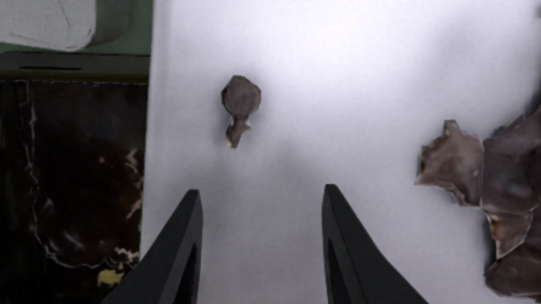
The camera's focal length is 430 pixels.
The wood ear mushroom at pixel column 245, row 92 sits 167 mm from the camera.
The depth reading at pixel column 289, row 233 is 194 mm.
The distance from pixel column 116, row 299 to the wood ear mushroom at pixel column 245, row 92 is 99 mm.
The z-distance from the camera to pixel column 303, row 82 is 172 mm.
